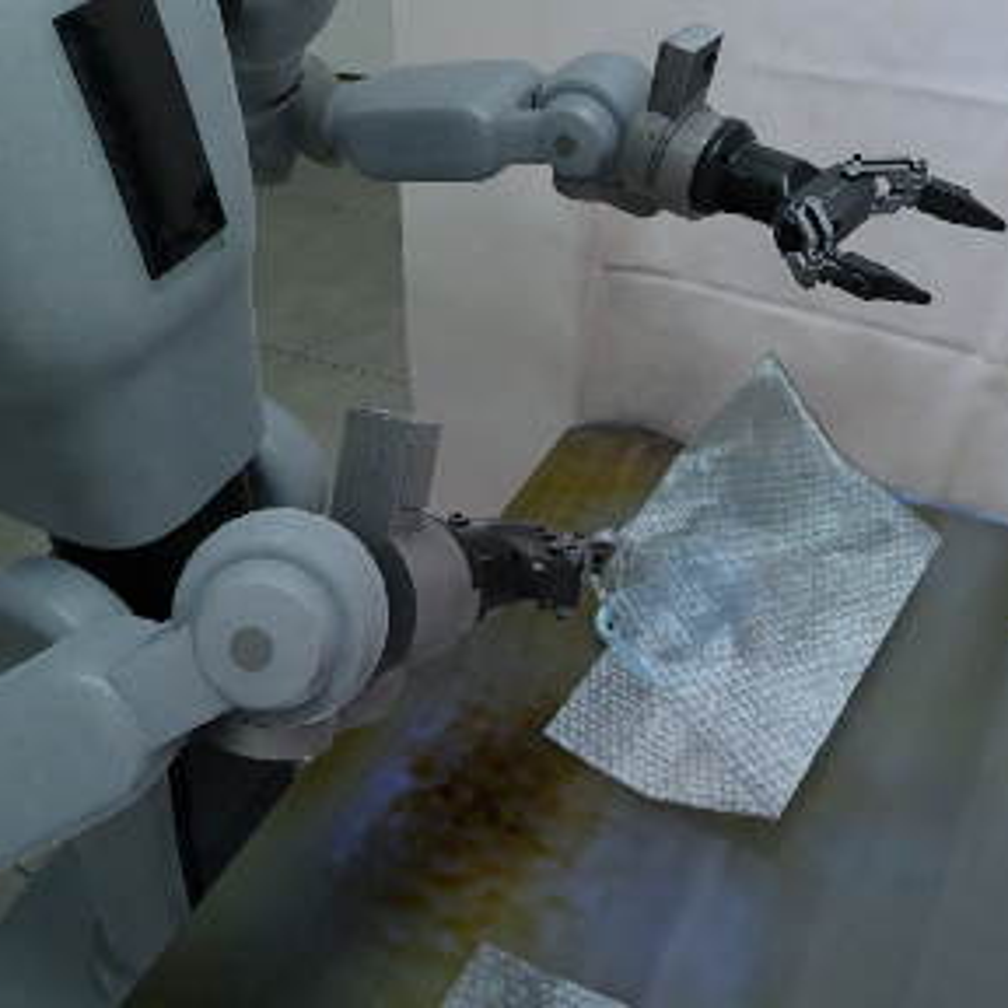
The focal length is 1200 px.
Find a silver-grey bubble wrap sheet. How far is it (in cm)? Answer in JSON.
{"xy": [708, 586], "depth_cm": 81.7}
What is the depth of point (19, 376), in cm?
66.8
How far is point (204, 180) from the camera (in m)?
0.685
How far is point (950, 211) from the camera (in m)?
0.814
